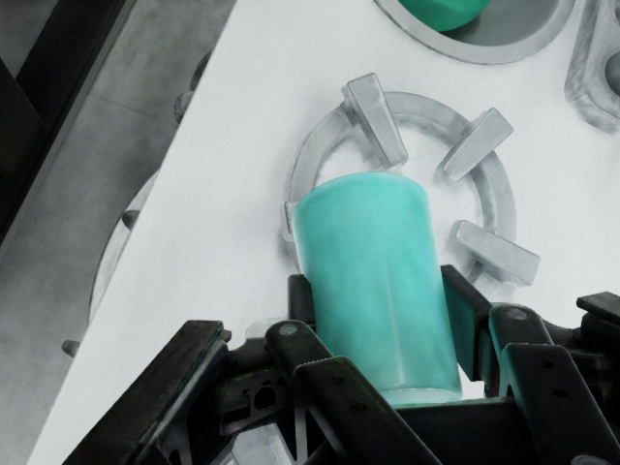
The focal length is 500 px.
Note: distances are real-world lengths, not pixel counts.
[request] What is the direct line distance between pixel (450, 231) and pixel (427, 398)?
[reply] 13.3 centimetres
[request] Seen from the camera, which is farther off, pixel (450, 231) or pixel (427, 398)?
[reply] pixel (450, 231)
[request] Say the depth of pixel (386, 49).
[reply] 28.8 centimetres
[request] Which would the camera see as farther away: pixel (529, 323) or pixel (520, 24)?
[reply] pixel (520, 24)
